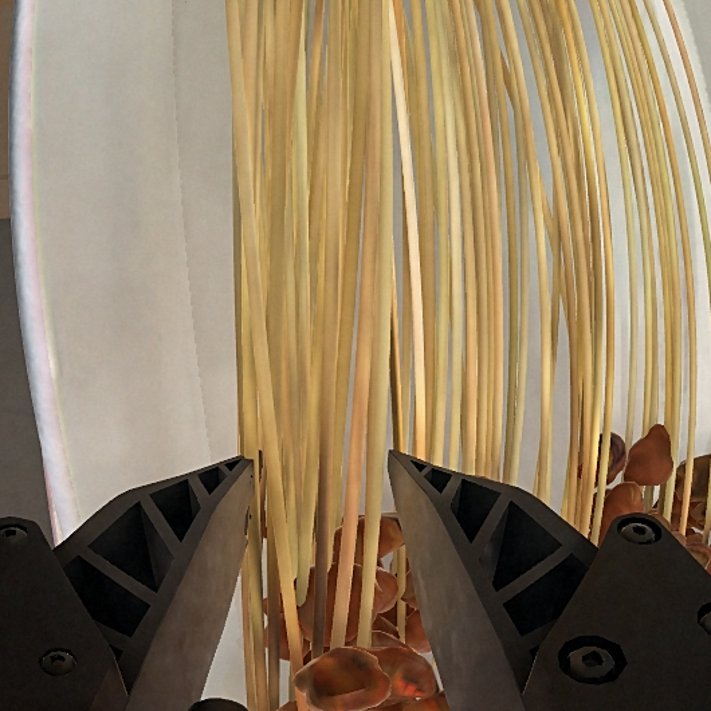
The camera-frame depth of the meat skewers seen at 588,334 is 5.8 in.
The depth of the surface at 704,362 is 7.0 in.
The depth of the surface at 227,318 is 6.4 in.
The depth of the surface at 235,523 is 3.4 in.
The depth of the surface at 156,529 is 2.6 in.
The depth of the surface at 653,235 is 6.6 in.
